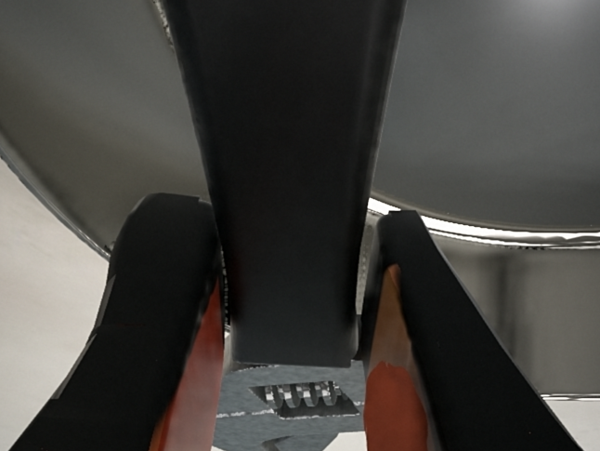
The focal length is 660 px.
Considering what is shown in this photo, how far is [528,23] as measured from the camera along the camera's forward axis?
125 mm

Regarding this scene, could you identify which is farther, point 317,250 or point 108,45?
point 108,45

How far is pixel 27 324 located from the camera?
244 millimetres

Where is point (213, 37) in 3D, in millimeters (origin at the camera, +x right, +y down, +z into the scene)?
(-7, -15, 54)

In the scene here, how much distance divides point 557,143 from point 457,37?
4.1 cm

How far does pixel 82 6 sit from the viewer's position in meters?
0.106

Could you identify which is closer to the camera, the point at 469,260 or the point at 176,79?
the point at 176,79

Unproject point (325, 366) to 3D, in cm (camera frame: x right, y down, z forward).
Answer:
(0.4, 2.2, 10.3)

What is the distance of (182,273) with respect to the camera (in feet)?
0.244

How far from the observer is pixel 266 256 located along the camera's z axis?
7.9cm

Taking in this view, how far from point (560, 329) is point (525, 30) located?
0.090 metres

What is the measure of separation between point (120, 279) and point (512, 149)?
0.359 feet

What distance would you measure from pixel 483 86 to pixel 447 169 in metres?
0.027

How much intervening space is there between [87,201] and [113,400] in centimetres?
6.5

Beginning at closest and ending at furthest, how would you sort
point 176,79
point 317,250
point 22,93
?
point 317,250, point 22,93, point 176,79

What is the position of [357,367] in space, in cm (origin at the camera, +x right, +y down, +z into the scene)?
(0.9, 2.3, 10.5)

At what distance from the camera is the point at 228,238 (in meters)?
0.077

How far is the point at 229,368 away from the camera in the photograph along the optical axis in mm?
109

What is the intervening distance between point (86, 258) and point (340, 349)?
0.128 metres

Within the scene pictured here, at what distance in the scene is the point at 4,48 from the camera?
0.093 metres

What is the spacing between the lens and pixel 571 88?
0.139 metres

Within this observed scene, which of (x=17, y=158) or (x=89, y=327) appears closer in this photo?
(x=17, y=158)

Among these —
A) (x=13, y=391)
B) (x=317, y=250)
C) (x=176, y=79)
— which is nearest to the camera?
(x=317, y=250)
